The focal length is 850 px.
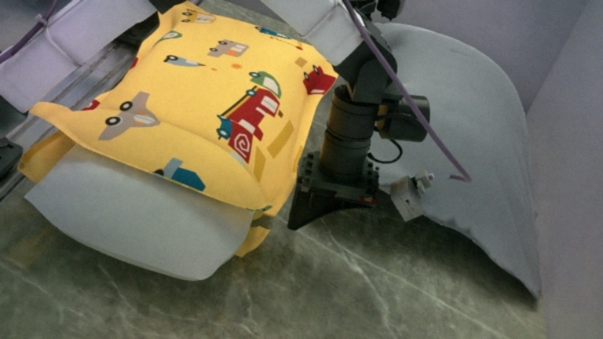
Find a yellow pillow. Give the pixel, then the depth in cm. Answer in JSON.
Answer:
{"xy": [264, 85], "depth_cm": 121.7}

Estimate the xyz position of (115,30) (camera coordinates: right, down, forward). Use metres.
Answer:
(-0.197, -0.147, 0.901)

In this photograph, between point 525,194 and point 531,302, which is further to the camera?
point 525,194

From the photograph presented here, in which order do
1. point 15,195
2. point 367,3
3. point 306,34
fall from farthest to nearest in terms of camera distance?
1. point 367,3
2. point 15,195
3. point 306,34

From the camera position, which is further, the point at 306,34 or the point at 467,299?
the point at 467,299

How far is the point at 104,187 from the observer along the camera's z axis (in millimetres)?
963

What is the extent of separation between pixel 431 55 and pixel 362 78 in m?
0.52

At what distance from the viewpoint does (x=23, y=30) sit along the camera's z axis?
138.0 centimetres

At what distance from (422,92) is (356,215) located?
0.22m

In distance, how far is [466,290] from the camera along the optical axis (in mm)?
1169

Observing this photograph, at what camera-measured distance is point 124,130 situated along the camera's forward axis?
1.02 m

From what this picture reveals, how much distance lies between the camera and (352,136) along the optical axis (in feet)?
3.32

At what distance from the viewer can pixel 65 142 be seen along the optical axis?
1057 millimetres

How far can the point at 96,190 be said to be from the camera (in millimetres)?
960

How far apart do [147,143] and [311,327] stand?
0.29 meters

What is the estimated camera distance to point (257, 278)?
3.443 ft

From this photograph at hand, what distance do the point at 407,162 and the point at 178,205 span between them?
0.38 metres

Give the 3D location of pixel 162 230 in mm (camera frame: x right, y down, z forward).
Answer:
(-155, 68, 952)
